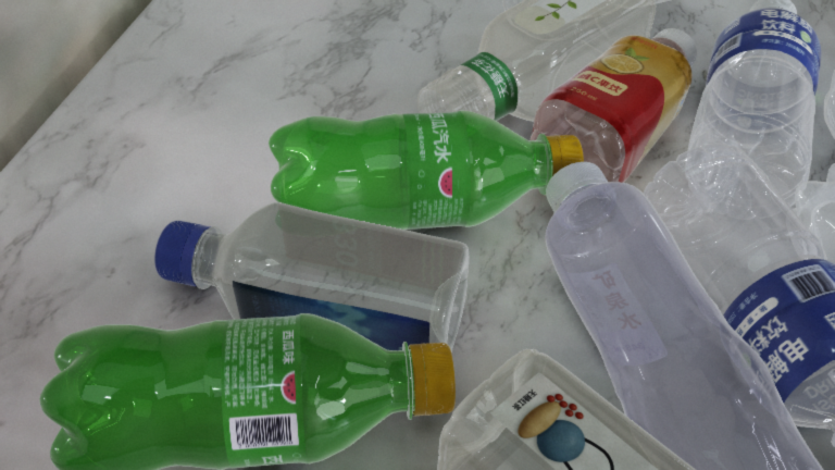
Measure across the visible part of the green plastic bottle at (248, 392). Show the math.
Physical size ≈ 14.8 cm
Endpoints: (40, 404), (425, 382)
Apparent size = √((425 - 40)² + (404 - 382)²) = 386 px
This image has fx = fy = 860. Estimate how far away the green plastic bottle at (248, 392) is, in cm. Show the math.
Depth = focal length × physical size / apparent size = 860 × 14.8 / 386 = 33.0 cm
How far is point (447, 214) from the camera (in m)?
0.438
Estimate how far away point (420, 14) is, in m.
0.617
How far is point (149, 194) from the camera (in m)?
0.486
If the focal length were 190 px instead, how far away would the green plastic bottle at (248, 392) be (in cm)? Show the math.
Depth = focal length × physical size / apparent size = 190 × 14.8 / 386 = 7.3 cm
